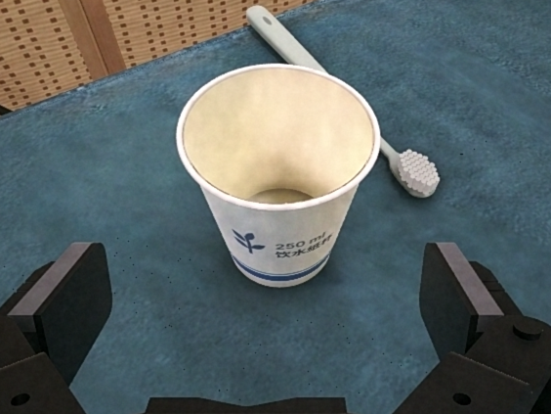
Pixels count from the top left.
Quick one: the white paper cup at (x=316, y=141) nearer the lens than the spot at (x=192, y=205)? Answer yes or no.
yes
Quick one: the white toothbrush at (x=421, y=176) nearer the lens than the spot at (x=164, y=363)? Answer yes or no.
no
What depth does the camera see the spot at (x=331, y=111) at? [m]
The depth is 0.223 m.
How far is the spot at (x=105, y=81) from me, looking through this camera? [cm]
Somewhere near 33.6 cm.
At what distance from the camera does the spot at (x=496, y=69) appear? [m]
It's about 0.336 m away.
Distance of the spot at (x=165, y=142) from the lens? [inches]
Close to 12.1 in.
